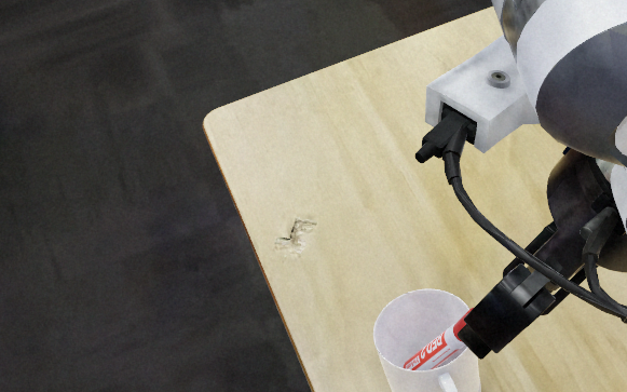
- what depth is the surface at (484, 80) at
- Maybe 558 millimeters.
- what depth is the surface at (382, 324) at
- Maybe 839 millimeters.
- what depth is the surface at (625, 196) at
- Maybe 532 millimeters.
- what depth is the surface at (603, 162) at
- Maybe 546 millimeters.
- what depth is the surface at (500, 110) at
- Maybe 540 millimeters.
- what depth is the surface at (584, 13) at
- Maybe 417 millimeters.
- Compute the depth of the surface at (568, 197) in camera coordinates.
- The camera is 583 millimeters from the surface at (568, 197).
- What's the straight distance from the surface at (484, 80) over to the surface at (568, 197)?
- Somewhere around 78 millimeters.
